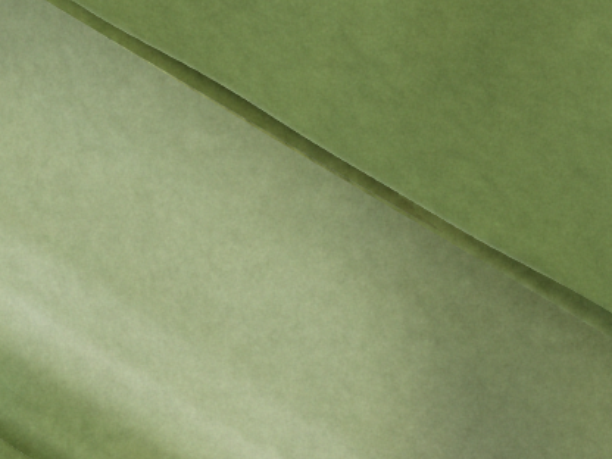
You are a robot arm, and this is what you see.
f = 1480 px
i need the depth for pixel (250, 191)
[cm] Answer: 23.1 centimeters
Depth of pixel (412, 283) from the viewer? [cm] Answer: 22.5 centimeters
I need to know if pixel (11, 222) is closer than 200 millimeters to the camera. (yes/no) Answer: no
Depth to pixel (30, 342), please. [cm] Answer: 26.6 centimeters
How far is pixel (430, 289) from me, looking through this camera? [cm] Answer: 22.4 centimeters
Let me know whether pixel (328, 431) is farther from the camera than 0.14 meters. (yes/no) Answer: yes
